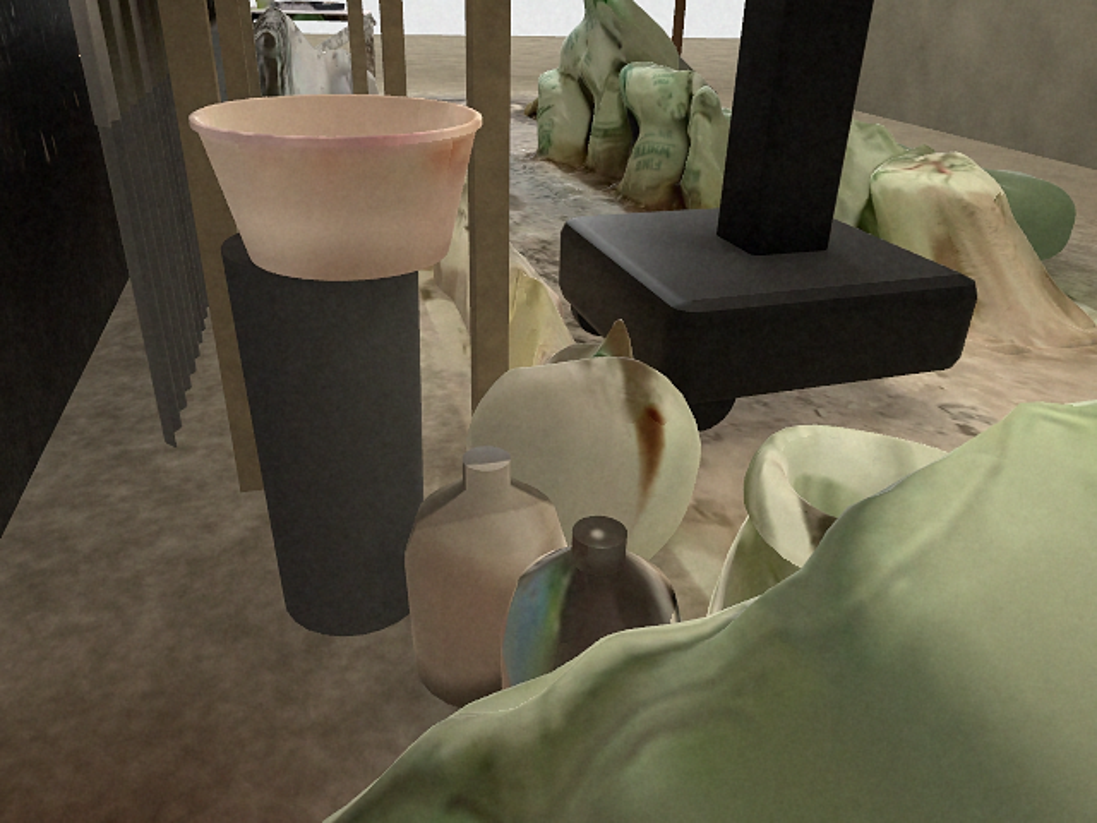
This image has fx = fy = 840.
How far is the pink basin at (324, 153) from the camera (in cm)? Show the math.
True span ~ 21.5 cm
Opposite edges: (221, 187), (462, 187)
Span in pixels = 462 - 221 = 241 px
Depth = focal length * true span / span in pixels = 840 * 21.5 / 241 = 74.9 cm
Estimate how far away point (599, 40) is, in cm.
313.8
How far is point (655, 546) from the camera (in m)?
1.083
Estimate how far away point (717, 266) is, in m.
1.449
